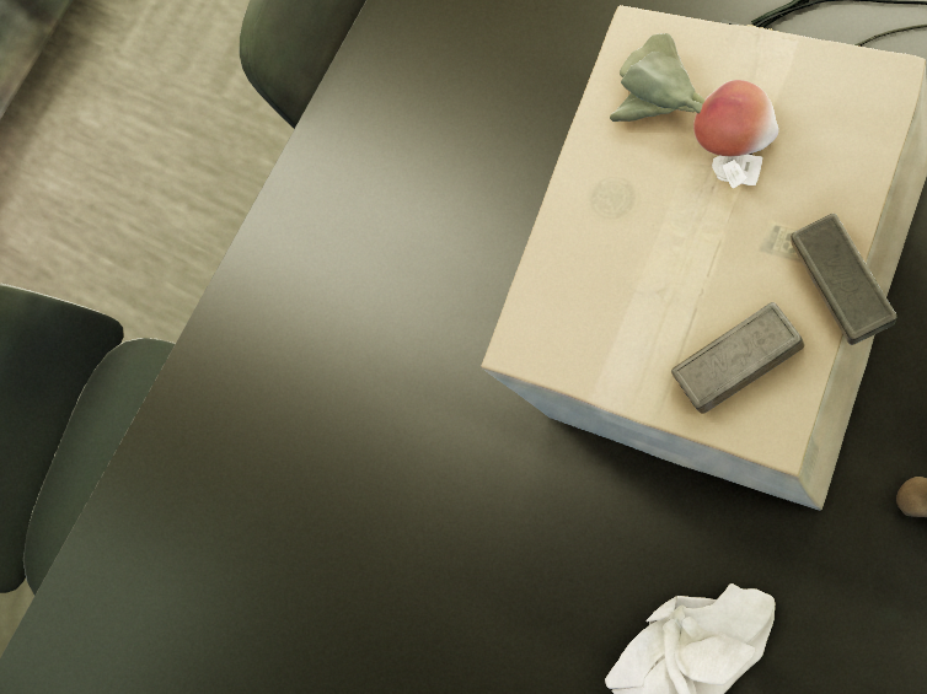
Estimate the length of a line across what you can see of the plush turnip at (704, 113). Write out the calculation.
Physical span ≈ 18.9 cm
Edges: (621, 66), (765, 147)
Span in the image = √((765 − 621)² + (147 − 66)²) = 165 px
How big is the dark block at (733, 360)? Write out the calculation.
Physical span ≈ 12.6 cm
Edges: (684, 393), (790, 323)
Span in the image = √((790 − 684)² + (393 − 323)²) = 127 px
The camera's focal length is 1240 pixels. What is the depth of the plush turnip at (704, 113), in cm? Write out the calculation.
Depth = focal length × physical span / span in the image = 1240 × 18.9 / 165 = 142.0 cm
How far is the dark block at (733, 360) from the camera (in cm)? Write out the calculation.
Depth = focal length × physical span / span in the image = 1240 × 12.6 / 127 = 123.0 cm
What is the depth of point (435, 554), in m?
1.591
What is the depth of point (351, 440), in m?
1.686
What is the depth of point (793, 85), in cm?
134.9
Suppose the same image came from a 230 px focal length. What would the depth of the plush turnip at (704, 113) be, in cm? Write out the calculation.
Depth = focal length × physical span / span in the image = 230 × 18.9 / 165 = 26.3 cm
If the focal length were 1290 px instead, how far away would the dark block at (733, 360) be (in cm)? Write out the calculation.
Depth = focal length × physical span / span in the image = 1290 × 12.6 / 127 = 128.0 cm
